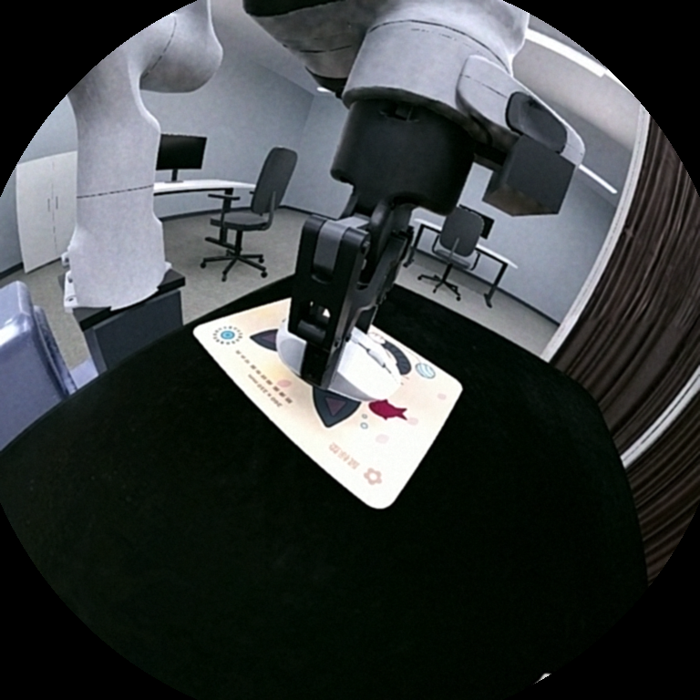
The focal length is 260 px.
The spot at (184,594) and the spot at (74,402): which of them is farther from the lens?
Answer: the spot at (74,402)
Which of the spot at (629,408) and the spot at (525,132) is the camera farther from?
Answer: the spot at (629,408)
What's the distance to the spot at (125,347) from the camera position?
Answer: 25.8 centimetres
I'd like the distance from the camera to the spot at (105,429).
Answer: 13.4 centimetres
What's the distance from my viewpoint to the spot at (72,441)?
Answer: 11.1 centimetres
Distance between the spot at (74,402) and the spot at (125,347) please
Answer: 14.6 centimetres
